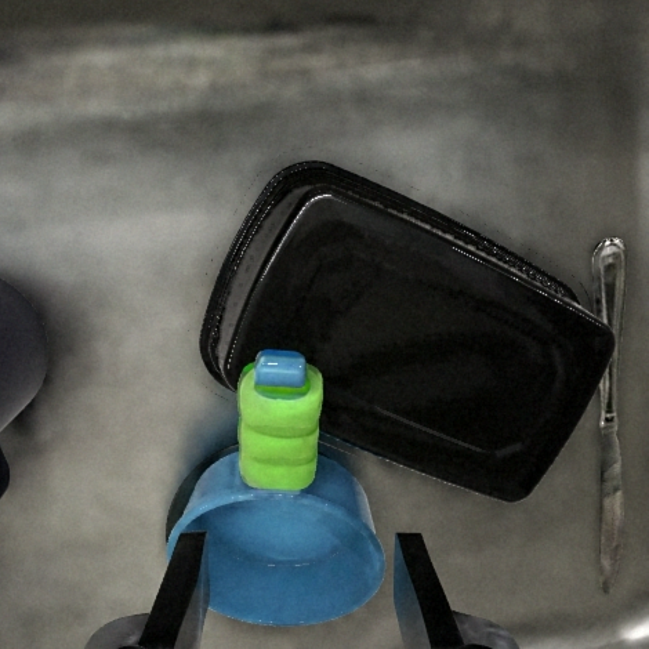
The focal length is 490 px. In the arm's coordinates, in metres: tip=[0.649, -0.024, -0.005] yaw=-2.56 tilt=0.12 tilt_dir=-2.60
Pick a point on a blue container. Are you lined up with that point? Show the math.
Blue container: at (304, 562)
Spot straight below the gripper: (278, 442)
Offset right in the image ≈ 0.024 m
Offset up in the image ≈ -0.121 m
Image right, in the arm's axes = (cos(yaw), sin(yaw)) = (cos(-2.56), sin(-2.56)) = (-0.836, -0.549)
Image up, in the arm's axes = (-sin(yaw), cos(yaw)) = (0.549, -0.836)
Move = offset right × image right + offset up × image up = 0.024 × (-0.836, -0.549) + (-0.121) × (0.549, -0.836) = (-0.086, 0.088) m
Goal = tip + move = (0.649, -0.024) + (-0.086, 0.088) = (0.563, 0.064) m
Length of the move = √((-0.086)² + 0.088²) = 0.123 m
Lined up (within 0.02 m)? 0.123 ≥ 0.02, so no
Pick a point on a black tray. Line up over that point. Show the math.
Black tray: at (449, 312)
Spot straight below the gripper: (278, 442)
Offset right in the image ≈ 0.085 m
Offset up in the image ≈ 0.048 m
Image right, in the arm's axes = (cos(yaw), sin(yaw)) = (cos(-2.56), sin(-2.56)) = (-0.836, -0.549)
Image up, in the arm's axes = (-sin(yaw), cos(yaw)) = (0.549, -0.836)
Move = offset right × image right + offset up × image up = 0.085 × (-0.836, -0.549) + 0.048 × (0.549, -0.836) = (-0.045, -0.087) m
Goal = tip + move = (0.649, -0.024) + (-0.045, -0.087) = (0.604, -0.111) m
Length of the move = √((-0.045)² + (-0.087)²) = 0.098 m
Already lined up (within 0.02 m)? 0.098 ≥ 0.02, so no
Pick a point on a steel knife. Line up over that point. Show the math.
Steel knife: at (612, 310)
Spot straight below the gripper: (278, 442)
Offset right in the image ≈ 0.206 m
Offset up in the image ≈ 0.039 m
Image right, in the arm's axes = (cos(yaw), sin(yaw)) = (cos(-2.56), sin(-2.56)) = (-0.836, -0.549)
Image up, in the arm's axes = (-sin(yaw), cos(yaw)) = (0.549, -0.836)
Move = offset right × image right + offset up × image up = 0.206 × (-0.836, -0.549) + 0.039 × (0.549, -0.836) = (-0.151, -0.146) m
Goal = tip + move = (0.649, -0.024) + (-0.151, -0.146) = (0.498, -0.170) m
Length of the move = √((-0.151)² + (-0.146)²) = 0.210 m
Already lined up (within 0.02 m)? 0.210 ≥ 0.02, so no
